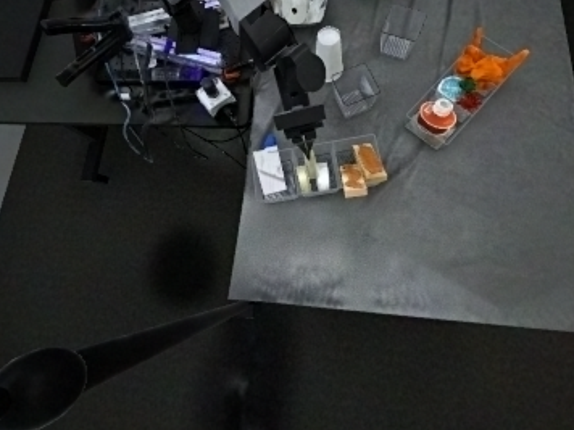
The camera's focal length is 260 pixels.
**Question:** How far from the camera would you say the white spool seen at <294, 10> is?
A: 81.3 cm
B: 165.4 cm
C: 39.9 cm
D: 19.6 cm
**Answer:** A

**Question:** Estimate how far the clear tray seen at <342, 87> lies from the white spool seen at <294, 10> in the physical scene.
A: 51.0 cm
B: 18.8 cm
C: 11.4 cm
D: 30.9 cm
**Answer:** D

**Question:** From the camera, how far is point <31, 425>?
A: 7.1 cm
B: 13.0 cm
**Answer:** B

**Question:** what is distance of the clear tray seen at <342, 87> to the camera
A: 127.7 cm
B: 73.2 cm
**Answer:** B

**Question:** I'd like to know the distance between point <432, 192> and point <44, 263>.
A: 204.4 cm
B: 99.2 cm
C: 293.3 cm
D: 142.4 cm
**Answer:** A

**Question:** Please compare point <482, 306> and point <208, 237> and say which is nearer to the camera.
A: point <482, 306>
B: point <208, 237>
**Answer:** A

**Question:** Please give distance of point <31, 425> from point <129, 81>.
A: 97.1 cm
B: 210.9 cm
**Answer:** A

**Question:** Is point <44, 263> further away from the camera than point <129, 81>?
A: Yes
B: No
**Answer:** A

